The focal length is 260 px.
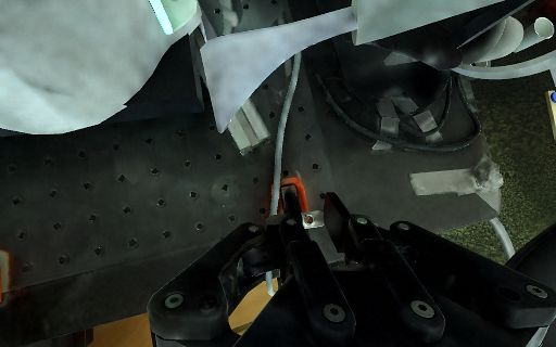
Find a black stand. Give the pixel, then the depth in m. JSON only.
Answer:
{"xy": [429, 86], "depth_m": 0.244}

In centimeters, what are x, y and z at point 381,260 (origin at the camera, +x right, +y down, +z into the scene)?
(3.7, 3.1, 9.4)

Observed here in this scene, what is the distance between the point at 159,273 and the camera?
0.211 metres

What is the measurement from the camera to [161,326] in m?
0.075

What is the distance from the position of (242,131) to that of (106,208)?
0.395 ft

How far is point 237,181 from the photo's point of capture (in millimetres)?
212

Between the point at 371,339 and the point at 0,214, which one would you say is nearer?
the point at 371,339

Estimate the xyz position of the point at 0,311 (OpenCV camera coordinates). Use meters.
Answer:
(-0.209, 0.104, 0.198)

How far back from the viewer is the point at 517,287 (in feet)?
0.290

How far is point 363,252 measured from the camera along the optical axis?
0.350ft

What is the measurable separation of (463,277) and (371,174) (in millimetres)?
139

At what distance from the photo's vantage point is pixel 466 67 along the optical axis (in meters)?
0.160

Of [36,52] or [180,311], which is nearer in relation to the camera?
[180,311]

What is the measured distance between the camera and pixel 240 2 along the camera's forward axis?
23.2 cm

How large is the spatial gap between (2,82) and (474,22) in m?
0.227

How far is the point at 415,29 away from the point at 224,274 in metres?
0.167

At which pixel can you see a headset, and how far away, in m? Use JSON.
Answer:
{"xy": [232, 74], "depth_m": 0.085}

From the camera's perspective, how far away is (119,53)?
14.4 cm

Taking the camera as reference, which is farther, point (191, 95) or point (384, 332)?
point (191, 95)
